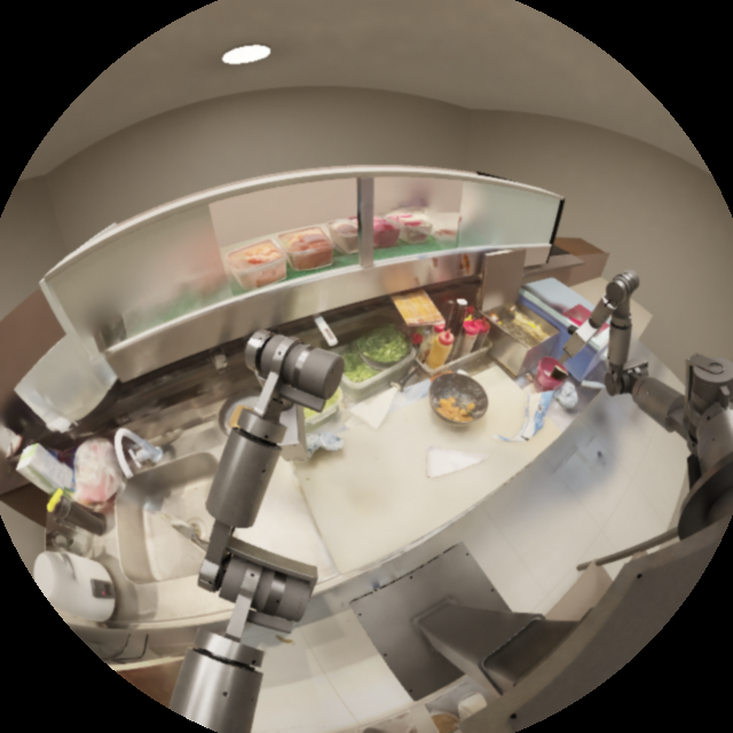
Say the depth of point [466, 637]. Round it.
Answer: 35cm.
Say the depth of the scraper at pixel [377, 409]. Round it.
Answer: 75cm.
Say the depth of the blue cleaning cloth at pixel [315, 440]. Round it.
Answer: 62cm.
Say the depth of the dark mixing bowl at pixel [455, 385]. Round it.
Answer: 78cm.
